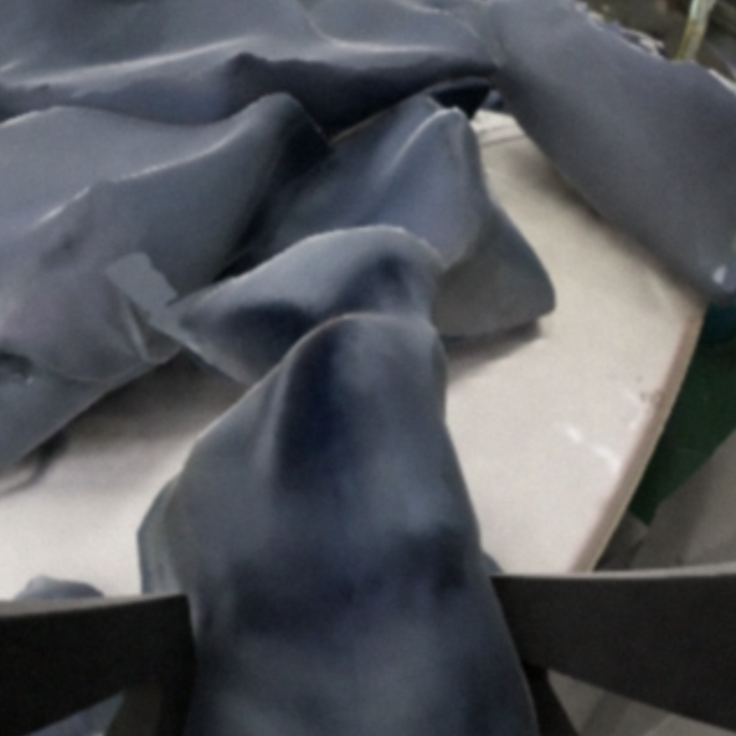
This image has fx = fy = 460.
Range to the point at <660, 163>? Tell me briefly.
About 395 mm.
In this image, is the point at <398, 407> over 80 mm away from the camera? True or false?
false
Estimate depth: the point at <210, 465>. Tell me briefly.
Looks like 77 mm.
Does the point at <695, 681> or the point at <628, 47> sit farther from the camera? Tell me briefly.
My answer is the point at <628, 47>.
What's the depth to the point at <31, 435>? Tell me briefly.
Close to 224 mm.
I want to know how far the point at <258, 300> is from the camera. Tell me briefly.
The depth is 101 mm.
